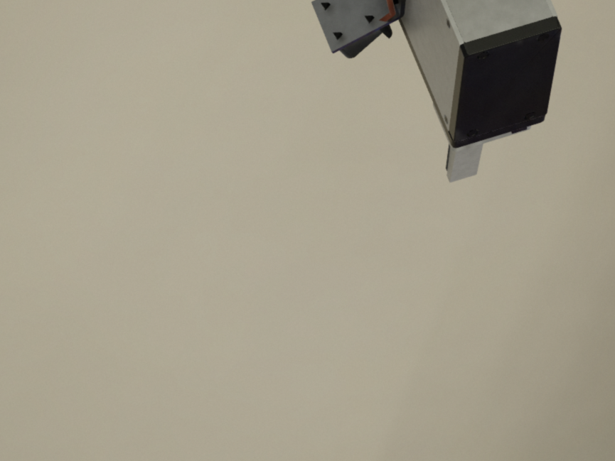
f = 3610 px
Measured from the camera, the point at x=495, y=119 is one hundred fifty-six centimetres away.
The segment joining the point at x=509, y=7 and the point at x=416, y=17 has a length of seven centimetres.
In this image, the depth of the point at x=416, y=17 is roughly one hundred fifty-six centimetres.
Measured in 3D, the distance from the point at x=490, y=60 to the point at x=447, y=67 is three centimetres.
The range from the camera to the point at x=447, y=67 is one hundred fifty-three centimetres.
Taking depth into account, the point at x=538, y=60 and the point at x=495, y=119 are five centimetres apart.
In this image, the depth of the point at x=509, y=7 is roughly one hundred fifty-one centimetres.
The distance between the lens and the point at x=448, y=82 is one hundred fifty-four centimetres.
